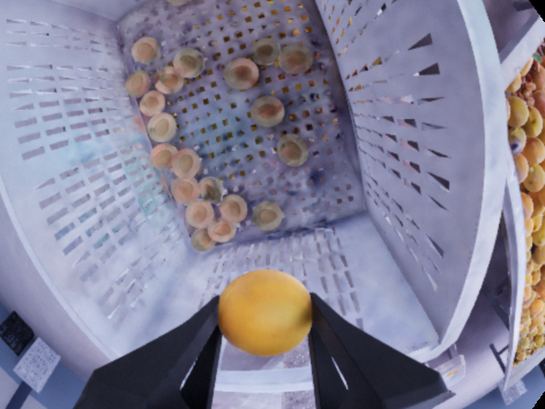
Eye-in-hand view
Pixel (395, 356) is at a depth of 0.046 metres.
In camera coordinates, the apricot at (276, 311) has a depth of 0.084 metres.
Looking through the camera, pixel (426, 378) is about 0.034 metres away.
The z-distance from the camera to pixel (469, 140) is 0.083 metres.
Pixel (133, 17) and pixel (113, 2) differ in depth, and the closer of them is pixel (113, 2).
